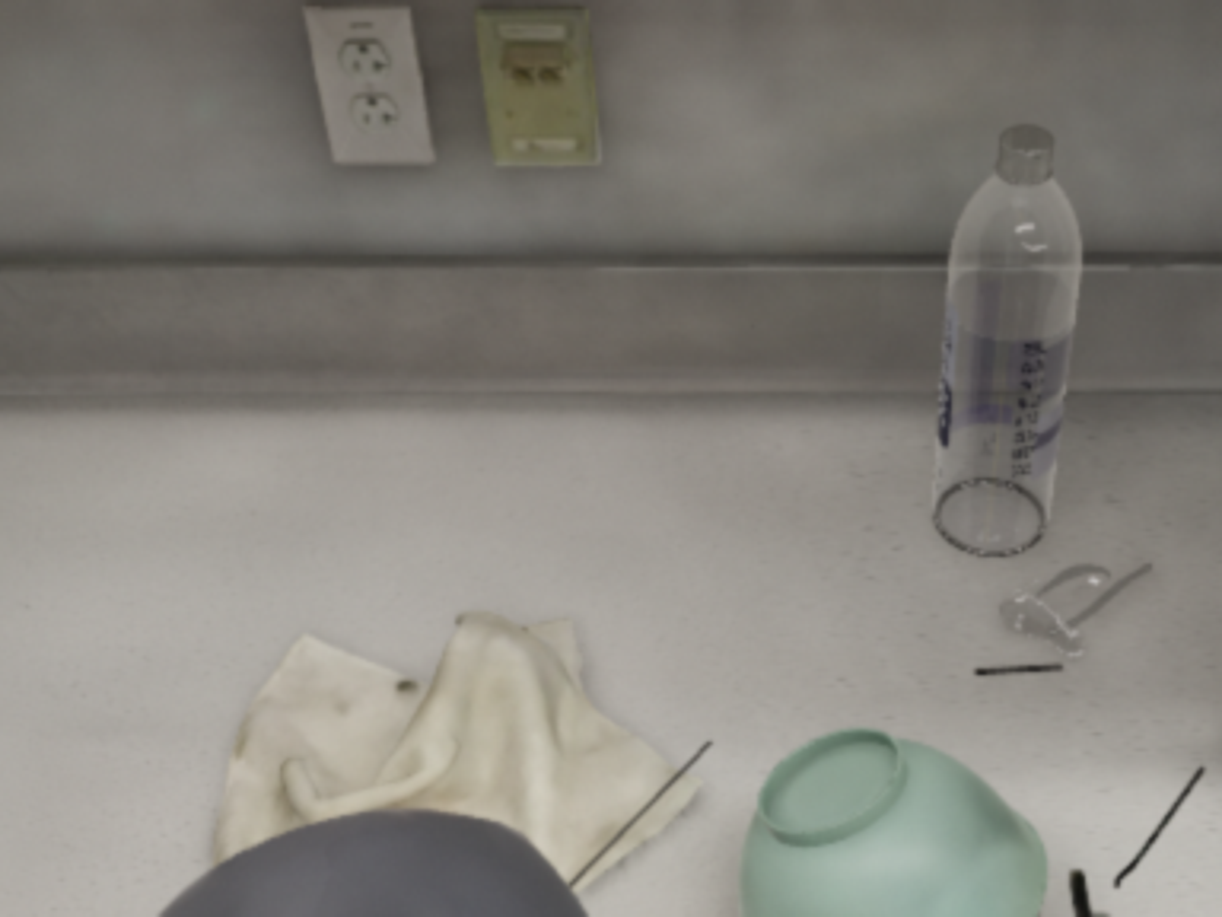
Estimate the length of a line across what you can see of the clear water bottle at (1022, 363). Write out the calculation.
Actual size ≈ 7.6 cm
Endpoints: (942, 356), (1068, 367)
Apparent size = √((1068 - 942)² + (367 - 356)²) = 126 px
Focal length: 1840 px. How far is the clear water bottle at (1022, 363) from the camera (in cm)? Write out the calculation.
Distance = focal length · actual size / apparent size = 1840 · 7.6 / 126 = 111.0 cm
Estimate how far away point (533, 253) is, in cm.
128.6
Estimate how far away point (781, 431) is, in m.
1.297
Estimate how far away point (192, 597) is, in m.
1.185
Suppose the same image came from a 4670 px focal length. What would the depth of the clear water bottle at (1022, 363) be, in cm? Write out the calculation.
Distance = focal length · actual size / apparent size = 4670 · 7.6 / 126 = 281.7 cm
